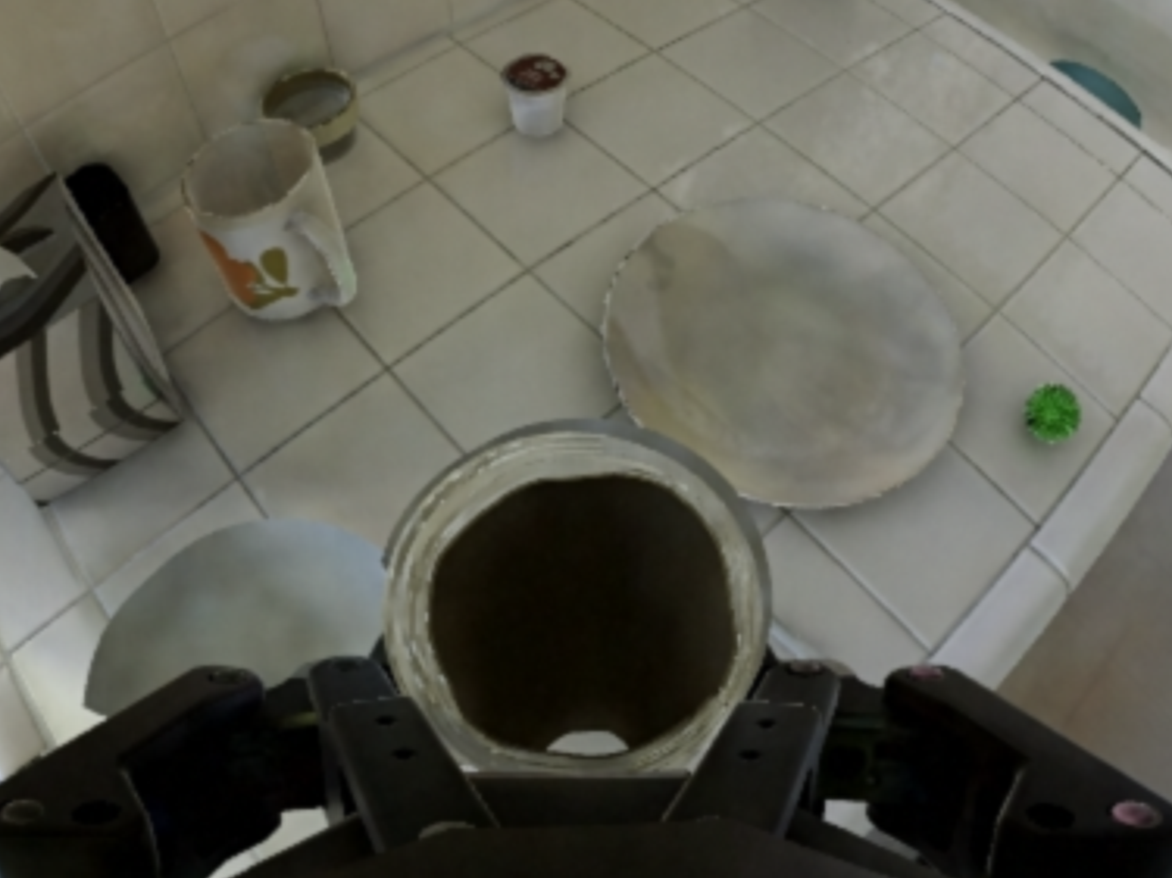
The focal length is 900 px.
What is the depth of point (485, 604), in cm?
17.6
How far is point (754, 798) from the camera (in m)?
0.086
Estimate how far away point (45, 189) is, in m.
0.433
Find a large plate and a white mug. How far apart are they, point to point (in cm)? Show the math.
Large plate: pixel (732, 351), depth ≈ 52.7 cm
White mug: pixel (260, 264), depth ≈ 49.0 cm
Offset in the image plane ≈ 28.0 cm
Depth offset = 52.7 − 49.0 = 3.7 cm
Distance = √(offset in the image plane² + depth offset²) = √(28.0² + 3.7²) = 28.2 cm
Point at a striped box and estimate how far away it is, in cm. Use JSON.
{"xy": [85, 401], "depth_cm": 44.1}
